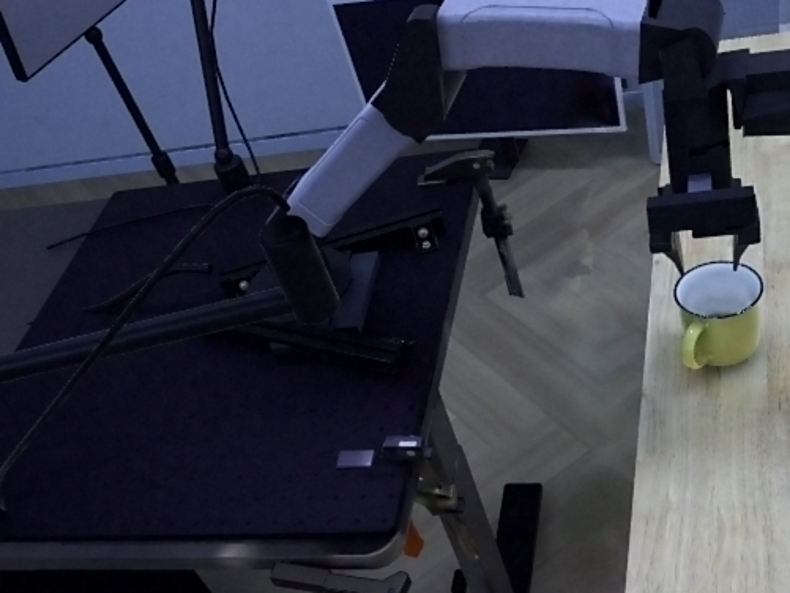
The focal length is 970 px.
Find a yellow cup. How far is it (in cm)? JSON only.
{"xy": [700, 298], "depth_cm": 113.9}
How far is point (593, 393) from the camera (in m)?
2.081
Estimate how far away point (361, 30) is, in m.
2.489
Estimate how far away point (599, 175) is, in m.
2.618
